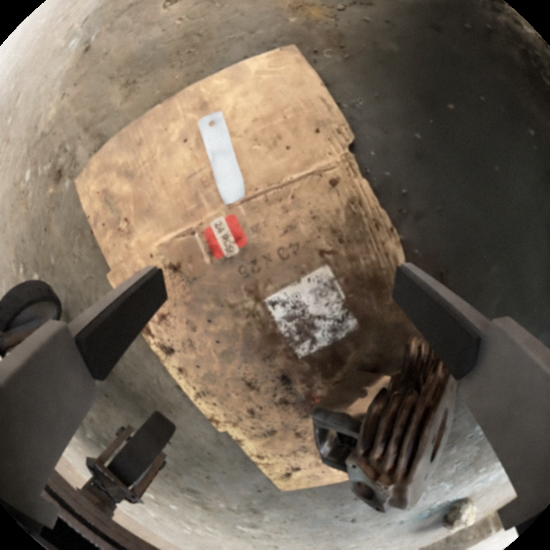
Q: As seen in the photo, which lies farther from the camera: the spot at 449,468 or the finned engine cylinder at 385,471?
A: I'd go with the spot at 449,468.
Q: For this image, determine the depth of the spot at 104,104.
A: 29.9 cm, roughly.
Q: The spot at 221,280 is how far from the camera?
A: Around 29.7 cm.
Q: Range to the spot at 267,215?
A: It's about 27.1 cm away.
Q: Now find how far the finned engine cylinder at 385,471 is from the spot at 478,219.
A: About 30.7 cm apart.
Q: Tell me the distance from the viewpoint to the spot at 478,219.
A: Roughly 24.0 cm.
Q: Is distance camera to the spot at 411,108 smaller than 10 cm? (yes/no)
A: No
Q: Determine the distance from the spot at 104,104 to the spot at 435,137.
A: 53.9 cm
